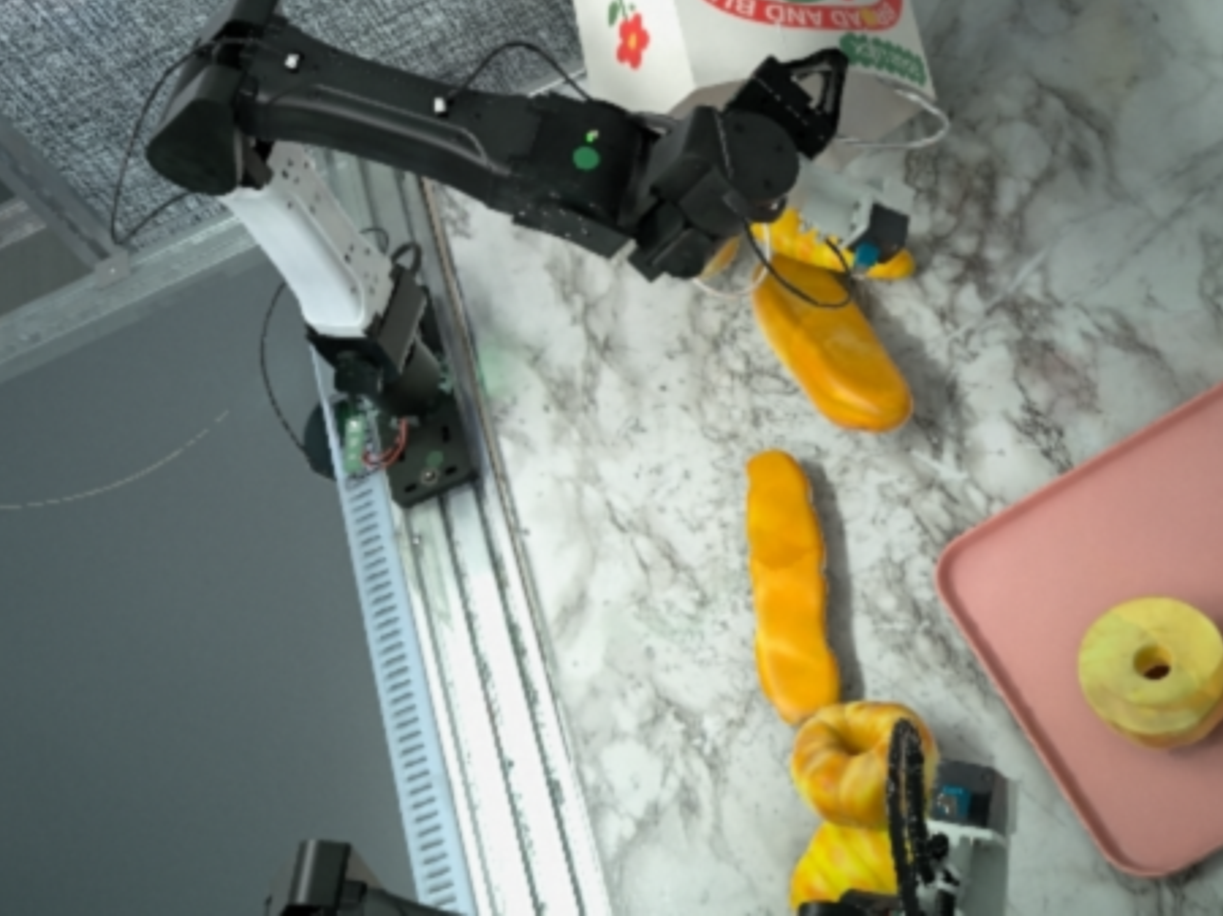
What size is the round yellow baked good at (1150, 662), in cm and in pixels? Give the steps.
Real span ≈ 9.3 cm
Edge pixels: (1121, 603), (1190, 741)
Apparent span = √((1190 - 1121)² + (741 - 603)²) = 154 px
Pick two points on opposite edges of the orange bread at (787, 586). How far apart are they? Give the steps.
Real span ≈ 5.1 cm
Edge pixels: (752, 591), (825, 582)
Apparent span = √((825 - 752)² + (591 - 582)²) = 74 px
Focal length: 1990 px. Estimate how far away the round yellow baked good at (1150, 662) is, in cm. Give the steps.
Depth = focal length × real span / apparent span = 1990 × 9.3 / 154 = 120.2 cm
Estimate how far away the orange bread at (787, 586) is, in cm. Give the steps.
Depth = focal length × real span / apparent span = 1990 × 5.1 / 74 = 137.1 cm
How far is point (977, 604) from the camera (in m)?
1.33
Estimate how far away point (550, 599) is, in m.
1.47
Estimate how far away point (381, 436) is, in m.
1.59
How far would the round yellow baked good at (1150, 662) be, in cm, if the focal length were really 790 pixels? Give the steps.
Depth = focal length × real span / apparent span = 790 × 9.3 / 154 = 47.7 cm
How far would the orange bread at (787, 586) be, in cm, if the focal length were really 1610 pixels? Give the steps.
Depth = focal length × real span / apparent span = 1610 × 5.1 / 74 = 111.0 cm
